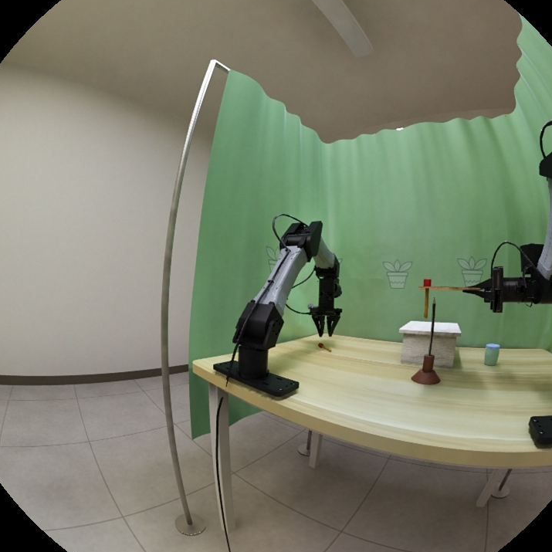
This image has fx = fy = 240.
(1) At what distance from the camera does the spot at pixel 503,431 appear, in centimetres?
Solution: 18.5 cm
(2) At what distance from the camera does the spot at pixel 307,407 appear, in centimetres?
Solution: 36.9 cm
(3) At what distance from the camera does the spot at pixel 89,296 appear, in centimetres?
Solution: 162.4 cm
